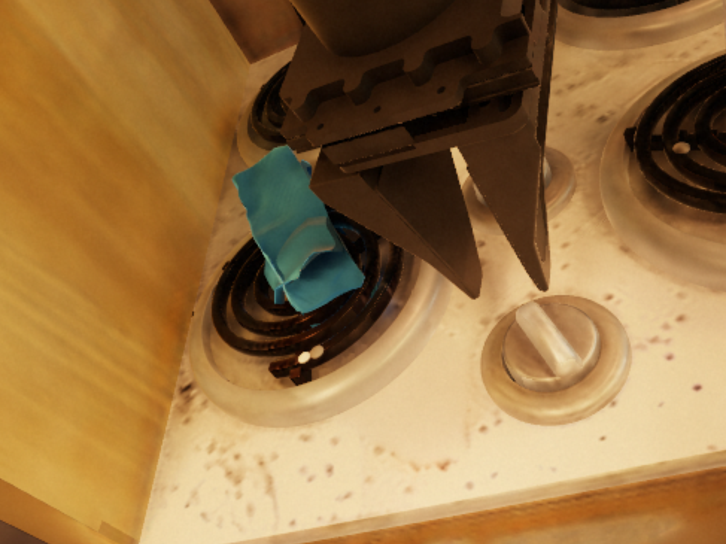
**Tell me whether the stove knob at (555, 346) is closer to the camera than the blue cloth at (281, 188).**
Yes

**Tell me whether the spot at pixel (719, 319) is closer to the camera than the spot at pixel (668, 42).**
Yes

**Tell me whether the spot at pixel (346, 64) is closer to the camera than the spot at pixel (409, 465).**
Yes

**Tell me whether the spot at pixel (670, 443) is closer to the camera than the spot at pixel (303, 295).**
Yes

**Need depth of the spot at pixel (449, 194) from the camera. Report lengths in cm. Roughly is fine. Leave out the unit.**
25

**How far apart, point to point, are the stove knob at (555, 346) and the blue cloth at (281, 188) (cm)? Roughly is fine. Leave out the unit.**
15

